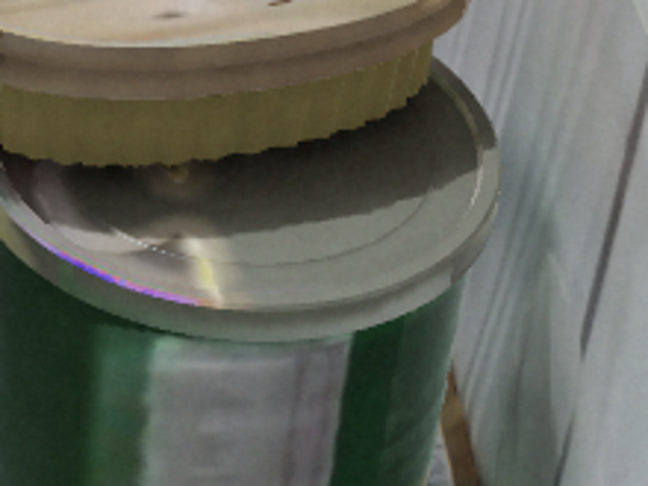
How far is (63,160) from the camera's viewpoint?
1.798 ft

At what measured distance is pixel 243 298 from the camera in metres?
0.518

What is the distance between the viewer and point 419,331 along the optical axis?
554 millimetres

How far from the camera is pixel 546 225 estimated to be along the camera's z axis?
0.607 metres

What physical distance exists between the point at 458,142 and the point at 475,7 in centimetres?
12.0

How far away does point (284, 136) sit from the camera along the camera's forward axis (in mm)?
562

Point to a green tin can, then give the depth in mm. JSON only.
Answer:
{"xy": [204, 269], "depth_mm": 528}

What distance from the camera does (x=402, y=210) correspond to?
55.3 cm

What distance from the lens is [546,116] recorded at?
1.993 feet

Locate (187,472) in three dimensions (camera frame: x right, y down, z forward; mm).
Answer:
(-34, 57, 556)

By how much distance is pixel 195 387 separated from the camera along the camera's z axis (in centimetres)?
53.7

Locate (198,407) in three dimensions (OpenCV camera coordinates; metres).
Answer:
(-0.030, 0.040, 0.542)

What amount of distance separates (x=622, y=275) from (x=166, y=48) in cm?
12.1

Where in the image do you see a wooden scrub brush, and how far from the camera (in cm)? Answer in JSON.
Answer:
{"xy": [266, 51], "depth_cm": 53.0}
